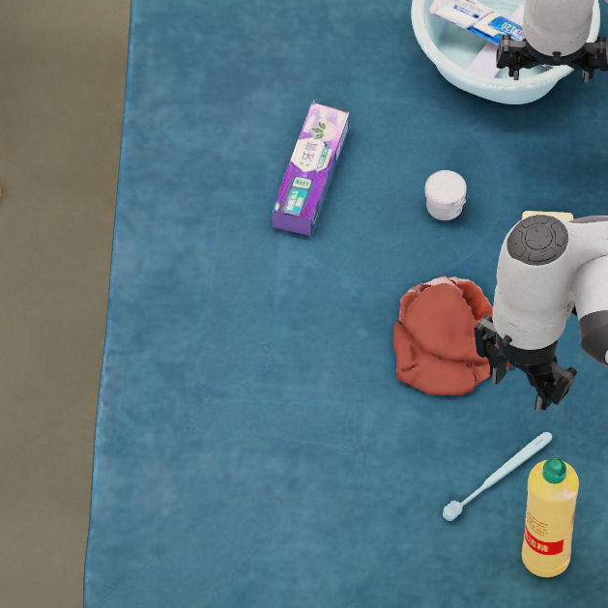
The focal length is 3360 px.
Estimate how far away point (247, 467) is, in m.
4.30
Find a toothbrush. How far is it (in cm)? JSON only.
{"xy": [453, 511], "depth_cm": 425.0}
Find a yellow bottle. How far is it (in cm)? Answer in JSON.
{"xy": [542, 556], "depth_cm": 416.8}
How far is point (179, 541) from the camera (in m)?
4.24
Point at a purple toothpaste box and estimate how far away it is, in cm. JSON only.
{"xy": [330, 141], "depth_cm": 455.0}
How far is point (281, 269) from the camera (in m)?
4.48
